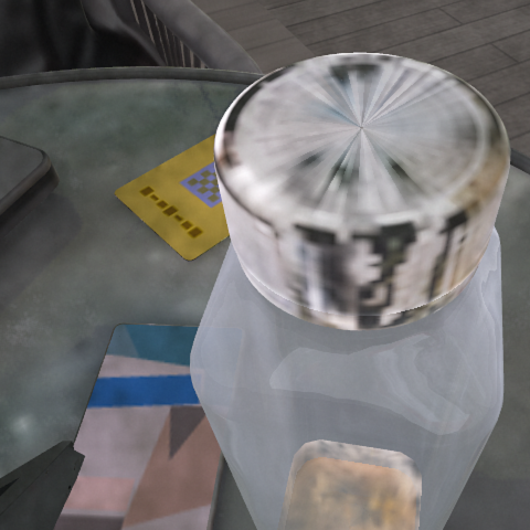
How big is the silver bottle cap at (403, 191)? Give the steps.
Real span ≈ 3.2 cm
Endpoints: (219, 191), (503, 191)
Apparent span = 503 - 219 = 284 px
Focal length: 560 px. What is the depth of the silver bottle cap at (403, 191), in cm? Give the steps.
Distance = focal length · real span / apparent span = 560 · 3.2 / 284 = 6.3 cm
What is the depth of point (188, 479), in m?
0.224
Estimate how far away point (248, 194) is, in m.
0.062
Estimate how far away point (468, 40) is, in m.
1.863
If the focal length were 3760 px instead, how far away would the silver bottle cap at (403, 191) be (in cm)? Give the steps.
Distance = focal length · real span / apparent span = 3760 · 3.2 / 284 = 42.4 cm
